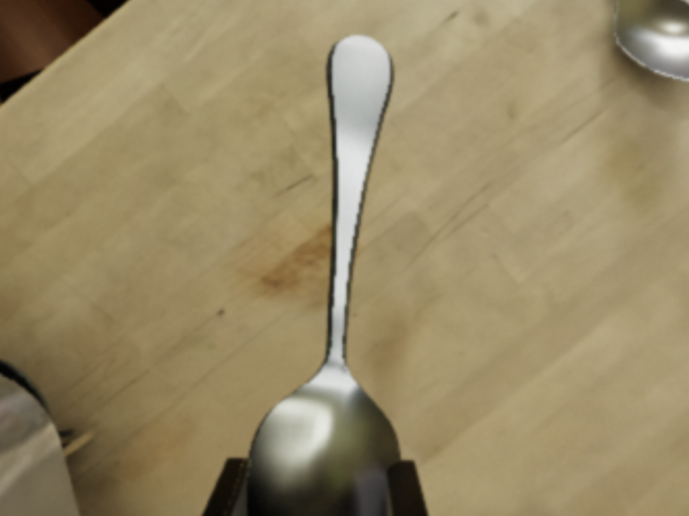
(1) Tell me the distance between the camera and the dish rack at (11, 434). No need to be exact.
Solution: 26 centimeters.
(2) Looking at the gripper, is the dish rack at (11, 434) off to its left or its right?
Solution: Left.
